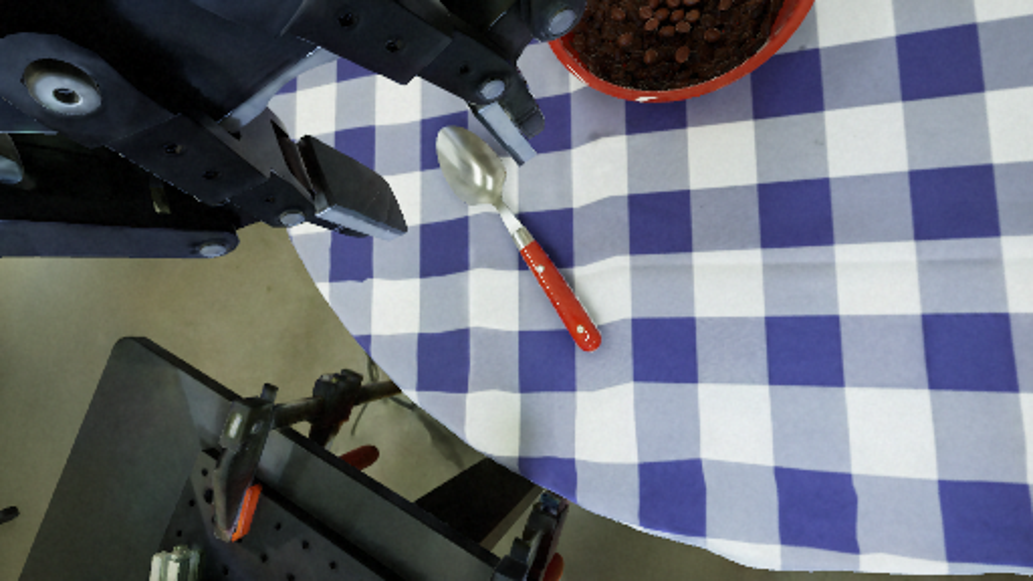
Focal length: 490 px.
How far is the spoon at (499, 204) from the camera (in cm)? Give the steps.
Actual span ≈ 17.9 cm
Edge pixels: (441, 131), (595, 323)
Apparent span = √((595 - 441)² + (323 - 131)²) = 246 px
Distance from the camera = focal length × actual span / apparent span = 490 × 17.9 / 246 = 35.7 cm
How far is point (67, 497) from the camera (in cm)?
42.3
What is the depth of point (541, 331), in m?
0.351
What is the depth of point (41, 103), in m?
0.059
